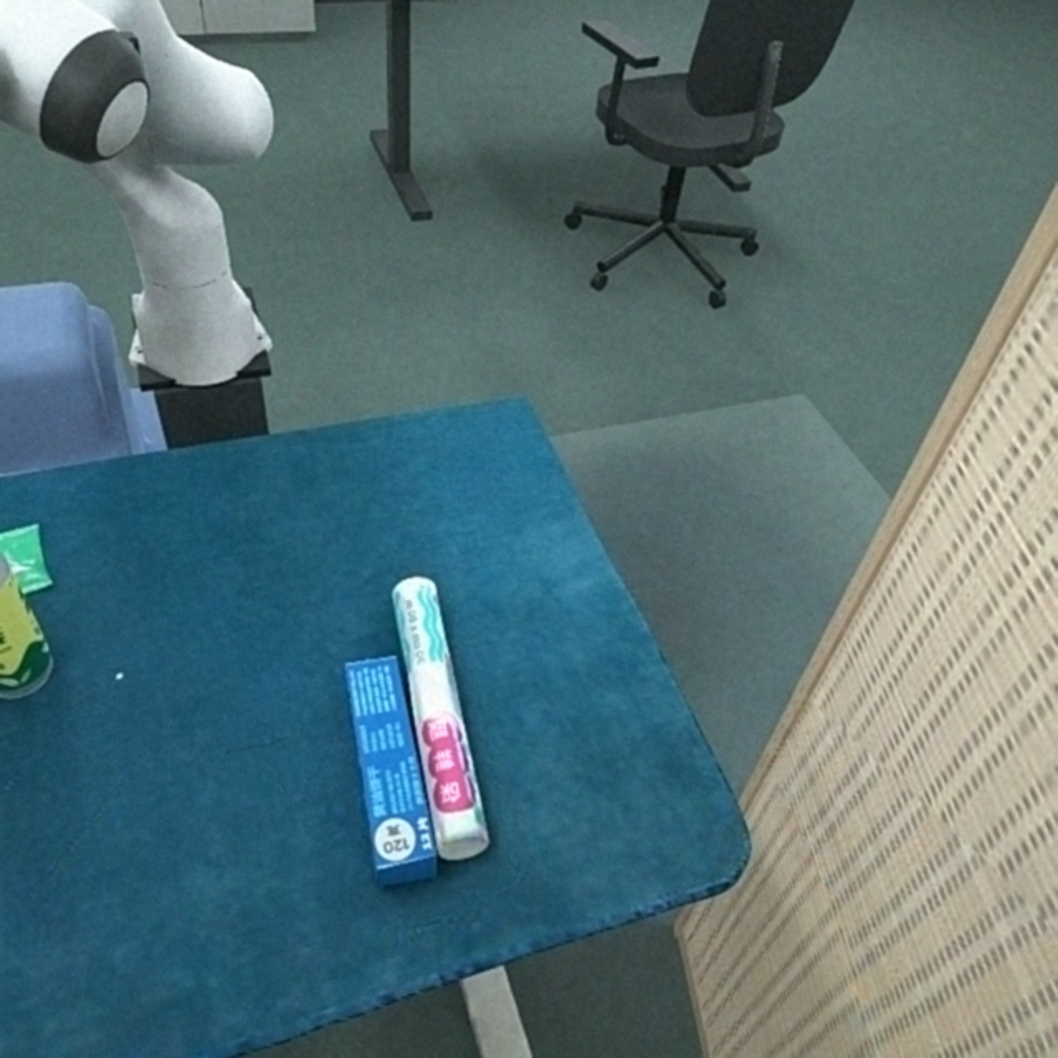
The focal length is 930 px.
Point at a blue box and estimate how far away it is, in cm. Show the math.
Pixel: (392, 762)
Opposite edges: (374, 659), (408, 881)
Span in the image = √((408 - 374)² + (881 - 659)²) = 225 px
Real span ≈ 21.4 cm
Depth = focal length · real span / span in the image = 930 · 21.4 / 225 = 88.5 cm
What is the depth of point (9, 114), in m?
0.726
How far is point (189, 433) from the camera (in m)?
1.304
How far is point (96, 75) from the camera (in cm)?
71.0
